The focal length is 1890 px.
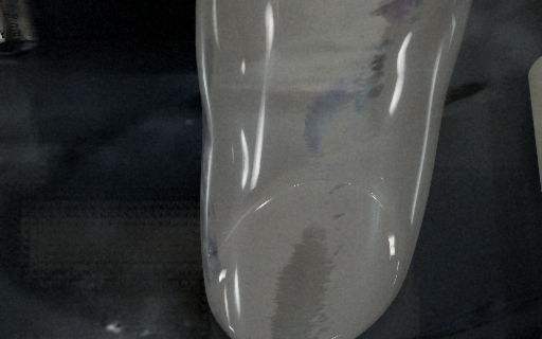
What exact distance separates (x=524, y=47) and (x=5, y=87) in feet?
0.64

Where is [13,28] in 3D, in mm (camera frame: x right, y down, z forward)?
(-96, -53, 704)

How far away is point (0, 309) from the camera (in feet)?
2.18

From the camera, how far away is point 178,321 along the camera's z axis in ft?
2.17

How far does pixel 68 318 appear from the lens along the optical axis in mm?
663

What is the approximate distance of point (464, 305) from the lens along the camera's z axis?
66.0 cm

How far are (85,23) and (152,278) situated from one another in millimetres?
101

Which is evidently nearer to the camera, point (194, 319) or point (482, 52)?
point (194, 319)

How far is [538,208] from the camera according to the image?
67.7 centimetres

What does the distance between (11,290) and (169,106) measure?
0.300ft

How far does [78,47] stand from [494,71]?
15.6 centimetres

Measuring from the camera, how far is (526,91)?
0.70 m

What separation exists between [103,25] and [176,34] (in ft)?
0.09

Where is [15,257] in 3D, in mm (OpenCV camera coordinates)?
(-91, 31, 674)

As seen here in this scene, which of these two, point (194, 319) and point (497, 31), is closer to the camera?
point (194, 319)

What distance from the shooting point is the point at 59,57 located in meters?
0.71

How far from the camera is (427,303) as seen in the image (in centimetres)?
66.1

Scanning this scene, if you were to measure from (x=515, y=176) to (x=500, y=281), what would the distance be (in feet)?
0.14

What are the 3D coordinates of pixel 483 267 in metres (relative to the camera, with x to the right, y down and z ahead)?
(0.075, 0.034, 0.667)

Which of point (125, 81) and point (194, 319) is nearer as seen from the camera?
point (194, 319)

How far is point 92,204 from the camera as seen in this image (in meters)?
0.68
